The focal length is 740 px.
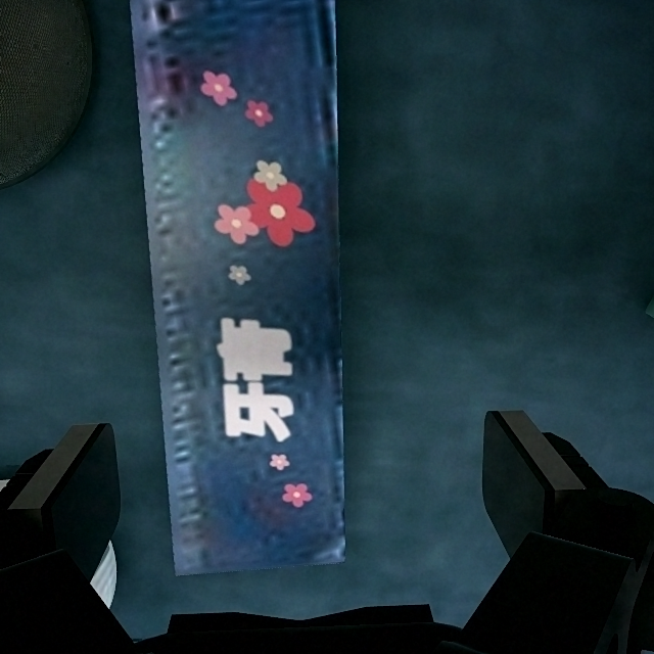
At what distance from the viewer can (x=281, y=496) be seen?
0.21 meters

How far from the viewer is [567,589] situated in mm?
80

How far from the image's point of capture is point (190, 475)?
208 millimetres

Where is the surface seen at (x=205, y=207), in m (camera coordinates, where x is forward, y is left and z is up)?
(0.188, 0.031, 0.030)

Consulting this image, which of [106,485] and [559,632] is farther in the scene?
[106,485]

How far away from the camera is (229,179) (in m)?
0.19

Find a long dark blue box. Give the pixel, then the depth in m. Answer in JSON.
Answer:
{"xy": [271, 102], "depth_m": 0.181}

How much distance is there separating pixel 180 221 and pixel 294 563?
10.5cm

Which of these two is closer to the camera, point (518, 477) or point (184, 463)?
point (518, 477)

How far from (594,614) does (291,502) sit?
0.467 feet

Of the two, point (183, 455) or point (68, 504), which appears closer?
point (68, 504)

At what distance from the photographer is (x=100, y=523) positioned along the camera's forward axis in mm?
138

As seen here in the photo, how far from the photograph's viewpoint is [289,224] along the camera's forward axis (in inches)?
7.46

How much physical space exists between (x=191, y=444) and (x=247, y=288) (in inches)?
1.86

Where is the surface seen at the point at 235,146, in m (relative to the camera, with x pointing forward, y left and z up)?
(0.184, 0.023, 0.045)

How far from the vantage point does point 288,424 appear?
0.20m

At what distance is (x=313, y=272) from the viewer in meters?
0.19

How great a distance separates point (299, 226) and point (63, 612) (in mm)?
127
